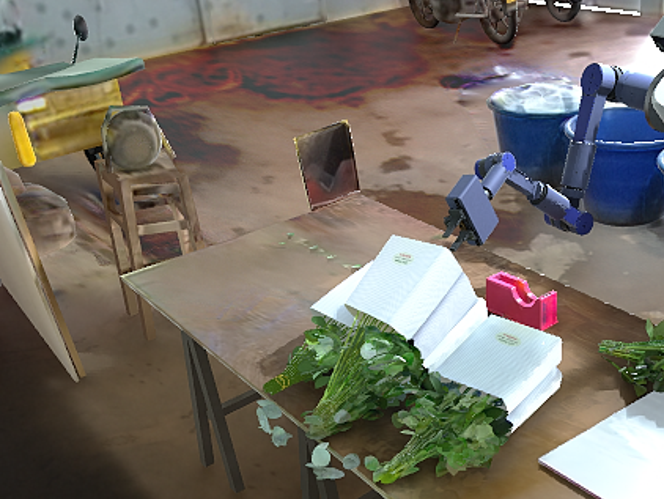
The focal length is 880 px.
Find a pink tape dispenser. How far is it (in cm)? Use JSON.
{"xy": [499, 288], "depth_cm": 229.9}
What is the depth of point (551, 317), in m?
2.25
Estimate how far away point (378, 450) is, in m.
1.87
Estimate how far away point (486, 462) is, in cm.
178.0
